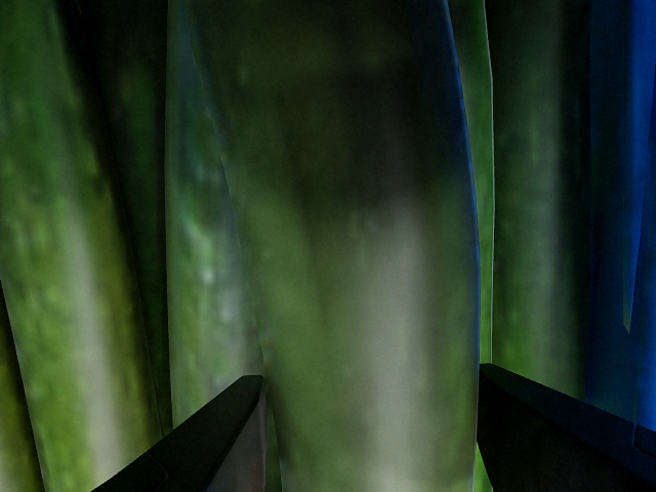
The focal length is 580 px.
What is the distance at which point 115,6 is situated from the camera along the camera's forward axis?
0.15 meters

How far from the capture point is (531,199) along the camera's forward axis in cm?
15.9

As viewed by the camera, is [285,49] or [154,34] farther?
[154,34]

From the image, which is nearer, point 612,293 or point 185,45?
point 185,45

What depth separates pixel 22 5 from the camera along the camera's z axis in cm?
13.2

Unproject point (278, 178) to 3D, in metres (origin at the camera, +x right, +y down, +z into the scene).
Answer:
(-0.006, -0.008, 0.073)

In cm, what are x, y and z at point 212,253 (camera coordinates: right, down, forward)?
(-2.7, 0.2, 13.6)

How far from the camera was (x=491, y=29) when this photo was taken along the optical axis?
5.91 inches

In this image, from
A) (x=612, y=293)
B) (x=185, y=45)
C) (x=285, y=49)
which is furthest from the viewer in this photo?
(x=612, y=293)

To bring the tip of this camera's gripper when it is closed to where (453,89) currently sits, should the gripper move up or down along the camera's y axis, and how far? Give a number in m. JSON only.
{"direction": "up", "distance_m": 0.049}

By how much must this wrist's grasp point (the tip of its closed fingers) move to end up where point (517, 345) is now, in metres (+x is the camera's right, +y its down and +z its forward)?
(0.050, 0.001, 0.062)

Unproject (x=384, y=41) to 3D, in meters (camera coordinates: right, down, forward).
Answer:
(0.007, -0.024, 0.067)

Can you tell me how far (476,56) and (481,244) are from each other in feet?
0.15

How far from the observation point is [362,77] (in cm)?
6.7

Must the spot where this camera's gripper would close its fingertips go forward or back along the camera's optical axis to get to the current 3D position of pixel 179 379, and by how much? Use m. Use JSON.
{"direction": "forward", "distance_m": 0.038}

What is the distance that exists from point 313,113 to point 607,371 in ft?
0.41

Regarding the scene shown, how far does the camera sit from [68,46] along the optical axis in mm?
139

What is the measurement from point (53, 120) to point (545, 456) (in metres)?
0.12

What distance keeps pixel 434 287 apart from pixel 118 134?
11.0 centimetres

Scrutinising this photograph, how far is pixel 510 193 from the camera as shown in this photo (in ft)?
0.52

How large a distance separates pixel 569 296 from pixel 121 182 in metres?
0.13

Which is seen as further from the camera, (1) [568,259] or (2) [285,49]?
(1) [568,259]

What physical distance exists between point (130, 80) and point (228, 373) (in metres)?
0.08

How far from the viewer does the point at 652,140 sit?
0.12 m

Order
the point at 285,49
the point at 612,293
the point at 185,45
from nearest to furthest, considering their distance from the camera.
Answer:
the point at 285,49, the point at 185,45, the point at 612,293

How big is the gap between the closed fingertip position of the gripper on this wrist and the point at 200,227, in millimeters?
54

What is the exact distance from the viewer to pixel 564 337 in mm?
169
